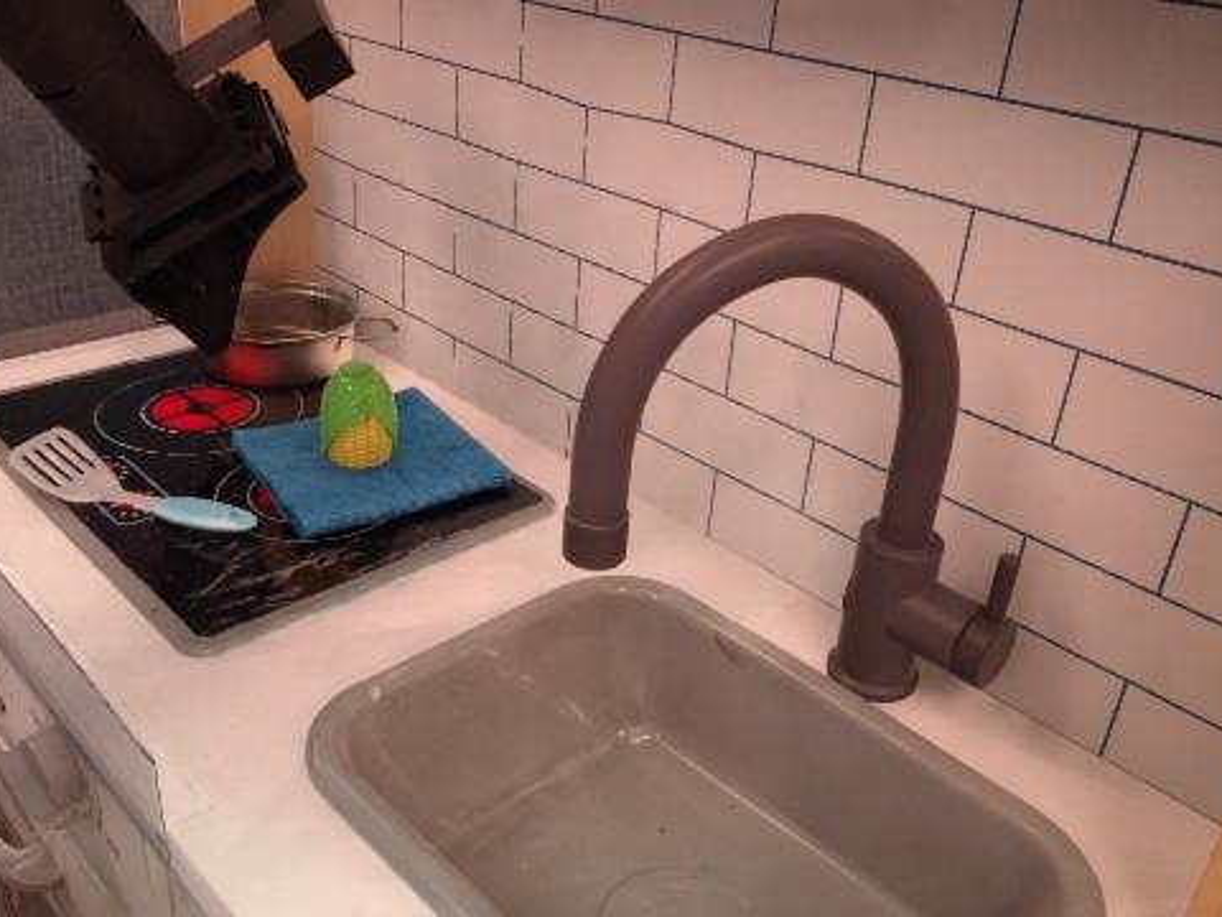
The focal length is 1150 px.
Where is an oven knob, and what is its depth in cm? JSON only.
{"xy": [52, 793], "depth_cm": 45.4}
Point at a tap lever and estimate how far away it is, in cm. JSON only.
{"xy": [983, 653], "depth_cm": 41.1}
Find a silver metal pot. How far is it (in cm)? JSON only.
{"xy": [299, 329], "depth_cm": 73.0}
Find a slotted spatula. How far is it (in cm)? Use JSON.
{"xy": [95, 482], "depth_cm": 54.5}
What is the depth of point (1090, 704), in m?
0.430
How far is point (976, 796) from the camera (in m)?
0.405
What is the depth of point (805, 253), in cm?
35.7
